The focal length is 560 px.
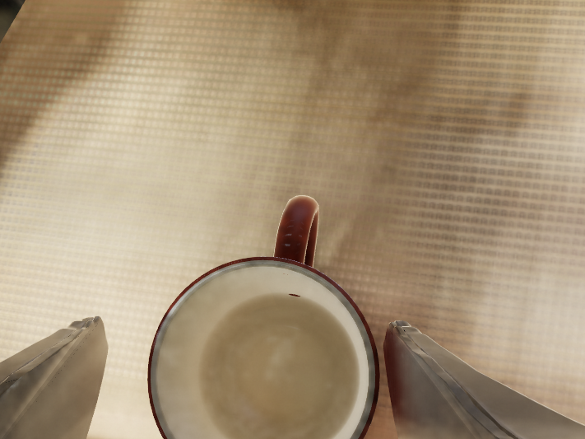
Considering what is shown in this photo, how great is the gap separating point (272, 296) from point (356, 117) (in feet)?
0.253

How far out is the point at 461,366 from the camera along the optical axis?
0.108m

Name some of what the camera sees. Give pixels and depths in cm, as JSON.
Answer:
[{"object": "small cup", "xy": [253, 407], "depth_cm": 18.5}]

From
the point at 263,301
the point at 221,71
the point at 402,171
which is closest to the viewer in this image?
the point at 263,301

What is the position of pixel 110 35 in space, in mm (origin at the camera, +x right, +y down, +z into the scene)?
(-78, -78, 239)

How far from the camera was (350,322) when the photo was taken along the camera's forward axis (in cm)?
15.5

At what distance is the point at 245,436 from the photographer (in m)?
0.178

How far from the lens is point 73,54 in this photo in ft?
0.782

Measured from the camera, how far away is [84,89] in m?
0.233

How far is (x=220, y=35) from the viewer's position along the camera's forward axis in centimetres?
23.2

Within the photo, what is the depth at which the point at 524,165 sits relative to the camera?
7.99 inches

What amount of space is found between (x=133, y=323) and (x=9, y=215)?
0.071 m

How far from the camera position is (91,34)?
9.45 inches

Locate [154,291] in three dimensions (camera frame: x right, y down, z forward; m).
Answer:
(-0.052, 0.027, 0.205)

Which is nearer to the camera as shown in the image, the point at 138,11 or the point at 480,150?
the point at 480,150

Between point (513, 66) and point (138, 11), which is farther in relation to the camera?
point (138, 11)

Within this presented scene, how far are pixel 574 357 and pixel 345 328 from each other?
75 mm

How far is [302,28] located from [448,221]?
0.319ft
